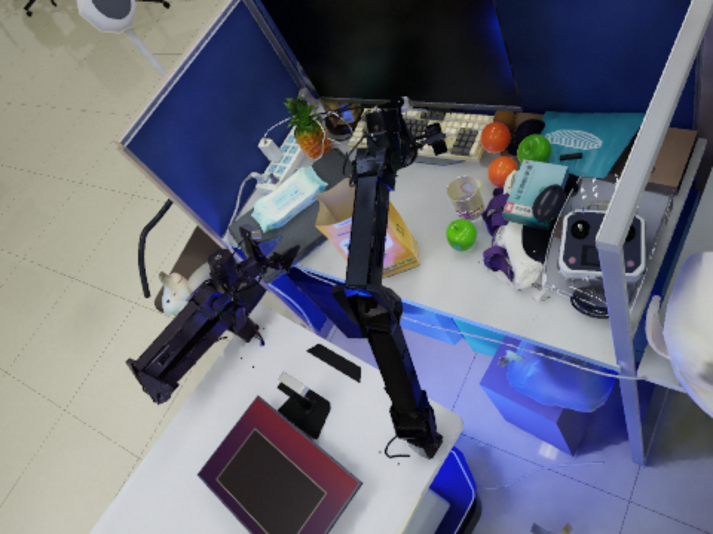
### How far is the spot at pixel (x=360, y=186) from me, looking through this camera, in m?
1.00

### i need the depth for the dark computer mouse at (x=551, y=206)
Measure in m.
1.26

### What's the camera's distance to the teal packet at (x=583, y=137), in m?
1.39

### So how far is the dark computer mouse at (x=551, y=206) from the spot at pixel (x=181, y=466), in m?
1.07

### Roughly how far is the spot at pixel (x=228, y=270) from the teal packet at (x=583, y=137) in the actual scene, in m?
0.90

